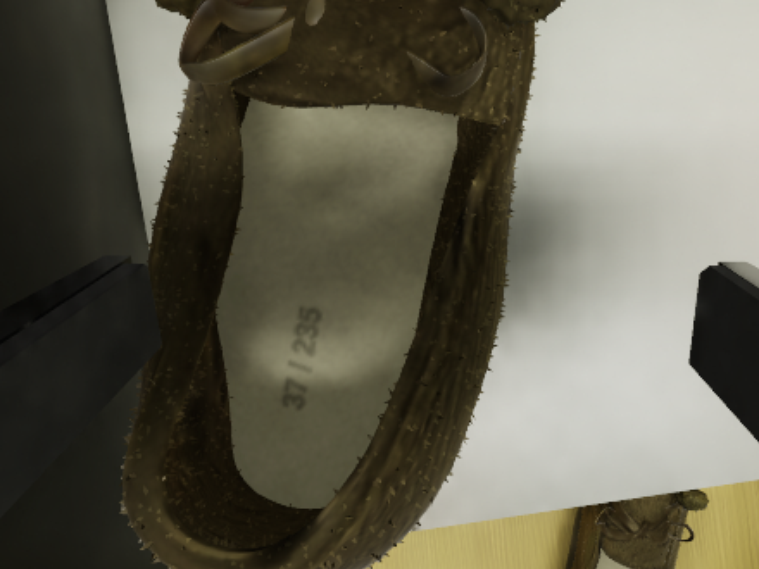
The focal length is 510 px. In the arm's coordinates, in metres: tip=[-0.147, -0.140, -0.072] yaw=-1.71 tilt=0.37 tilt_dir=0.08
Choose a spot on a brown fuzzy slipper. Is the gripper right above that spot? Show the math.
Brown fuzzy slipper: at (325, 373)
Spot straight below the gripper: (431, 296)
Offset right in the picture ~ -0.035 m
Offset up in the picture ~ -0.026 m
Picture right, in the arm's axes = (cos(yaw), sin(yaw)) = (cos(-1.71), sin(-1.71)) = (-0.139, -0.990)
Picture up, in the arm's axes = (-sin(yaw), cos(yaw)) = (0.990, -0.139)
Move = offset right * picture right + offset up * picture up = -0.035 * (-0.139, -0.990) + (-0.026) * (0.990, -0.139) = (-0.021, 0.038) m
Goal = tip + move = (-0.147, -0.140) + (-0.021, 0.038) = (-0.168, -0.102) m
Length of the move = sqrt((-0.021)**2 + 0.038**2) = 0.043 m
Lined up (within 0.02 m)? 0.043 >= 0.02, so no
